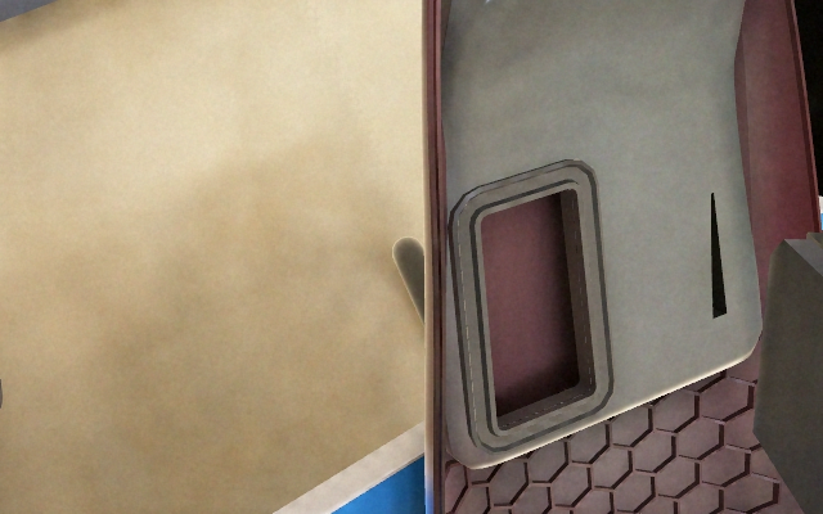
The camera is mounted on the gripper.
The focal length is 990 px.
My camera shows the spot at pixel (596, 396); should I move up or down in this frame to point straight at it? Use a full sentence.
In the camera picture, the jaws need to travel toward the spot at pixel (596, 396) by going down.
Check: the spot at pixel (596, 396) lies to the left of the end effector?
No.
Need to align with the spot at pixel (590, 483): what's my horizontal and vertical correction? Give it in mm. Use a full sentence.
The horizontal and vertical correction to target the spot at pixel (590, 483) is 45 mm to the right and 99 mm down.
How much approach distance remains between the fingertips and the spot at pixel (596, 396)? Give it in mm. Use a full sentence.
Looking down the gripper's axis, the fingertips are behind the spot at pixel (596, 396) by 105 mm.
